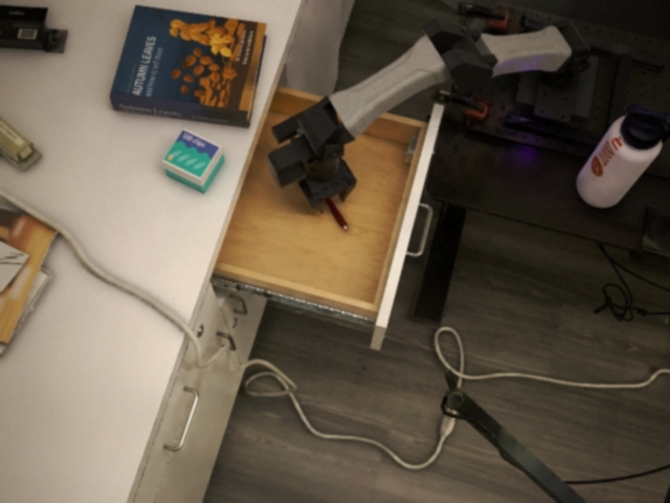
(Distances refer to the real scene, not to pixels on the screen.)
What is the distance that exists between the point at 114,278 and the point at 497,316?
121.7 cm

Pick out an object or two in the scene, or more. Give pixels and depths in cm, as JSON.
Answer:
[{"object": "hardcover book", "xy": [191, 77], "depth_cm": 144.5}, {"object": "white bottle", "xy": [601, 177], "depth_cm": 146.2}, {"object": "cord", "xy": [447, 424], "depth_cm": 212.8}, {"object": "magazine", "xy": [22, 238], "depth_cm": 135.5}]

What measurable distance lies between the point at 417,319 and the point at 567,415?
0.462 m

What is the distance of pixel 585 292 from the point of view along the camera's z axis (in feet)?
7.506

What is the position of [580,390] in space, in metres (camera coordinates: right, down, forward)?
(0.644, 0.364, 2.192)

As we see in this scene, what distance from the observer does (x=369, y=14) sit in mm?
2592

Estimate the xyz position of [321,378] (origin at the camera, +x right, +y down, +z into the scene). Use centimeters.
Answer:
(-3.4, 33.3, 218.7)

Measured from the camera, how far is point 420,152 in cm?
153.5

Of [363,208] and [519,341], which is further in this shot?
[519,341]

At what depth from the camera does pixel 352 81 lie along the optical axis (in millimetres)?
2506

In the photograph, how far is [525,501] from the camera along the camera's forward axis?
2.090m

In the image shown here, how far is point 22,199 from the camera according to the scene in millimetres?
1403

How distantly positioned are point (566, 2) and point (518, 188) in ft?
1.443

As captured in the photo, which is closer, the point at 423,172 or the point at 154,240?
the point at 154,240

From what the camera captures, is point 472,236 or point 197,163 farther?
point 472,236

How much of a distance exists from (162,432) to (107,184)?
424 millimetres

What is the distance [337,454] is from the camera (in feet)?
6.955

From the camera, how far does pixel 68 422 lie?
4.184ft
